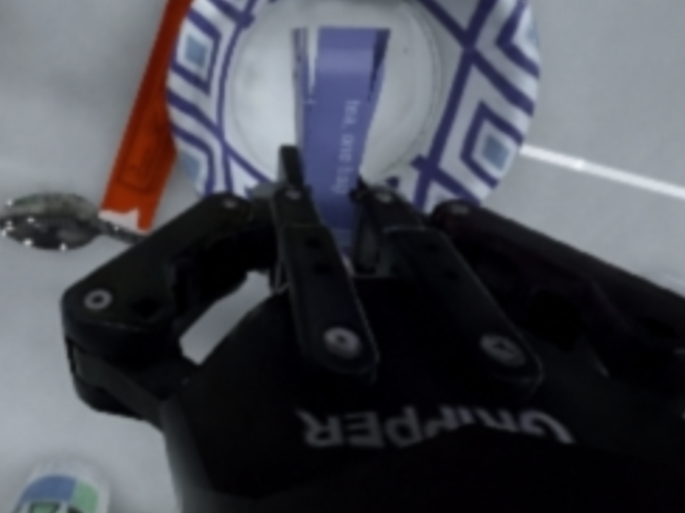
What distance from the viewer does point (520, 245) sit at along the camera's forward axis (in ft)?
0.402

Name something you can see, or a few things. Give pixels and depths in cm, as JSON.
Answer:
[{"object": "metal spoon", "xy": [74, 222], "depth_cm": 20.9}, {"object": "purple tea packet", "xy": [321, 133], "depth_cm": 12.8}]

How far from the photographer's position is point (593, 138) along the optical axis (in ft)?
0.863

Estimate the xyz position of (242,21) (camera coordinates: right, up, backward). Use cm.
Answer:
(-4.4, 10.3, -17.0)

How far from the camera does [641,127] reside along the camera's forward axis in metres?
0.266

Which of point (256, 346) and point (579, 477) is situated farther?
point (256, 346)

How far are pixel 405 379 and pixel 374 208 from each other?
53mm

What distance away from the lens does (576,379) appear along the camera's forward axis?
9.5cm

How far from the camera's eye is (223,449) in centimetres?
6.5

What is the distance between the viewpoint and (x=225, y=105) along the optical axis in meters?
0.194

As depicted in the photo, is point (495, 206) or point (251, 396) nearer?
point (251, 396)

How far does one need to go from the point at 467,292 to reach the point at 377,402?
0.030 m

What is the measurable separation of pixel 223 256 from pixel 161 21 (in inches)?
5.25

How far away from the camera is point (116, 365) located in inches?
3.01

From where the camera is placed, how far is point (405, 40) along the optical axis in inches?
8.06

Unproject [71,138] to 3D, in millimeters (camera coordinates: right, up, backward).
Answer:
(-141, 59, -187)

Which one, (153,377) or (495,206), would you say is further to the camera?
(495,206)

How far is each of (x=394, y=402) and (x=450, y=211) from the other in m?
0.065
